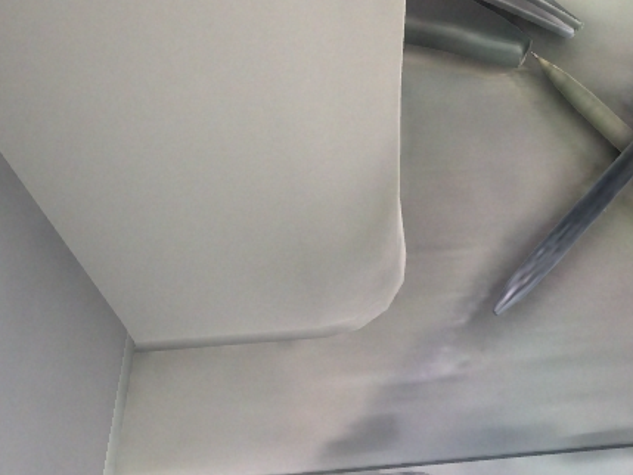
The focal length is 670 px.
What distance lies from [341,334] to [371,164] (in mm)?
57

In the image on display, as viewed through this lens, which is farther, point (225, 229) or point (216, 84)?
point (225, 229)

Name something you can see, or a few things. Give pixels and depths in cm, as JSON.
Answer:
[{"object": "dark tapered cylinder", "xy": [477, 30], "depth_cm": 20.8}]

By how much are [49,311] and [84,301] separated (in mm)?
15

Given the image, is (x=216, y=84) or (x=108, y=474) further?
(x=108, y=474)

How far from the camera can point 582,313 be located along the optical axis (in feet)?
0.534

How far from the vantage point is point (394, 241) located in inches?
6.23

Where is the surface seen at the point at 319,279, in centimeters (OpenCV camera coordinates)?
(0.1, 0.9, 14.7)

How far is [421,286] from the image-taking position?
0.562 feet

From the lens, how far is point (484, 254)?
0.572ft

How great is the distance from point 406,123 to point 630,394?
9.7 cm

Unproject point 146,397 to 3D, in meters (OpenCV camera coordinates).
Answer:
(-0.038, 0.036, 0.164)

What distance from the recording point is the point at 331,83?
0.327ft

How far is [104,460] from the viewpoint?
0.147 m

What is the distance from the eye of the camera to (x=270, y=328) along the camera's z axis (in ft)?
0.540

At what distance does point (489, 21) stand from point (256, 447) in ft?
0.479

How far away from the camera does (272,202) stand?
123 mm

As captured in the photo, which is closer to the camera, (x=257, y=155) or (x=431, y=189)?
(x=257, y=155)
